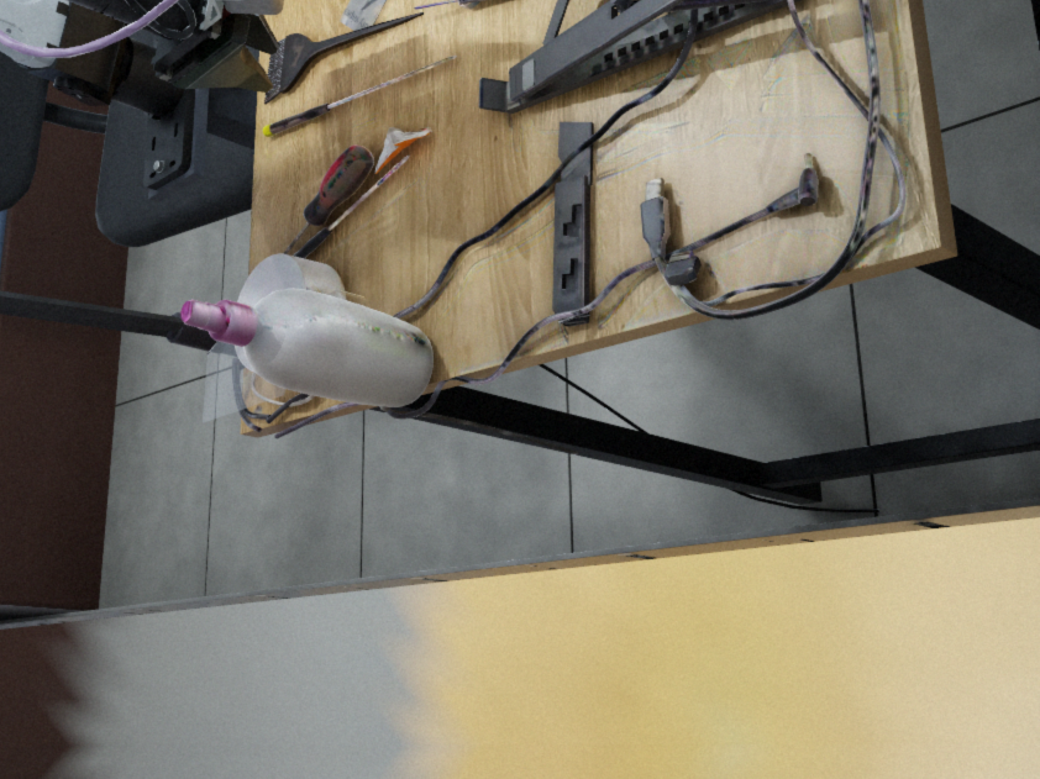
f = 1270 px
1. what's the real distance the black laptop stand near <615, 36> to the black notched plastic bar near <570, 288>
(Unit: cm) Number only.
15.9
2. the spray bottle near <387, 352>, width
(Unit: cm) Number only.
6.7
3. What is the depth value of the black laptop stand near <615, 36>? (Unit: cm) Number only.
77.0
